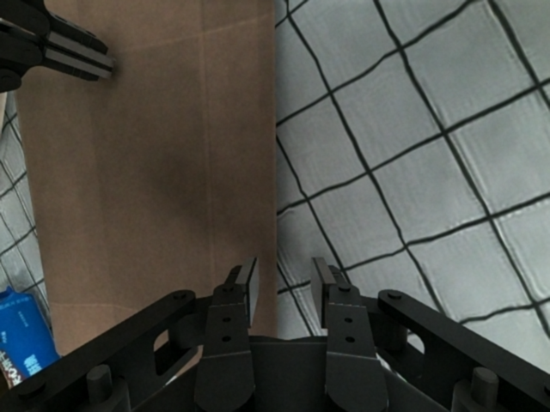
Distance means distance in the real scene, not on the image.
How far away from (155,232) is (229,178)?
7.7 cm

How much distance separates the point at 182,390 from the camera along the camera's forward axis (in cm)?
6.3

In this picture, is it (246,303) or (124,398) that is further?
(246,303)

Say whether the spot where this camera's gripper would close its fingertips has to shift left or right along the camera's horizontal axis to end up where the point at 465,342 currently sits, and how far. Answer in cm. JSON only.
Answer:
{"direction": "right", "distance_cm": 5.0}

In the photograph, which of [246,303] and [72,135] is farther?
[72,135]

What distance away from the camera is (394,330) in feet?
0.32

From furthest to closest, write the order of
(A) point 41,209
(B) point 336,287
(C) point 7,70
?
(A) point 41,209
(C) point 7,70
(B) point 336,287

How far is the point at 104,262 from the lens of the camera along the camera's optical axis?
22.2 centimetres

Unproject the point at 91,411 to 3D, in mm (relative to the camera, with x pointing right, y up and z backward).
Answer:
(-45, -50, -64)

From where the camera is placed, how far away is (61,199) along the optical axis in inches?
8.43

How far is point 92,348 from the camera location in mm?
76

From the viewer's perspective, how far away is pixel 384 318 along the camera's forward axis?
0.10 m

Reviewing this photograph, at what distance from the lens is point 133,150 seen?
0.19 metres

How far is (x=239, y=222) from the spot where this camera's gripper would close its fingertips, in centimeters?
4.6

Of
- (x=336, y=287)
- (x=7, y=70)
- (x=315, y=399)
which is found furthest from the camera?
(x=7, y=70)

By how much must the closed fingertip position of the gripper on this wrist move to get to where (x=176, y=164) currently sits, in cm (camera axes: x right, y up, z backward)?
(-7.4, 6.9, -3.3)

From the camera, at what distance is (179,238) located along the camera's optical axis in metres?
0.19

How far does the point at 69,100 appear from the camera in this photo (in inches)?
7.94

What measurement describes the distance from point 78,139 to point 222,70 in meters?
0.13

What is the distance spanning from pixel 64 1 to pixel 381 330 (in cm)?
28.9

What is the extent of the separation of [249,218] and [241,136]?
0.167 feet

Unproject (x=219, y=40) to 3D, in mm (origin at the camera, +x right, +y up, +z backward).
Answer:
(-33, 98, -156)

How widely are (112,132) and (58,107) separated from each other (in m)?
0.05

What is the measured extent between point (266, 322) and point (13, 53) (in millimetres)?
211

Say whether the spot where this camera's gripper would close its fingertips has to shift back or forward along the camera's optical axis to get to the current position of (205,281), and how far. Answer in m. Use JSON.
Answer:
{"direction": "forward", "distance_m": 0.040}

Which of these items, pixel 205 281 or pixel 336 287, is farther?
pixel 205 281

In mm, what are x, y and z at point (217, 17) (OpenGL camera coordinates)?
(-33, 110, -154)
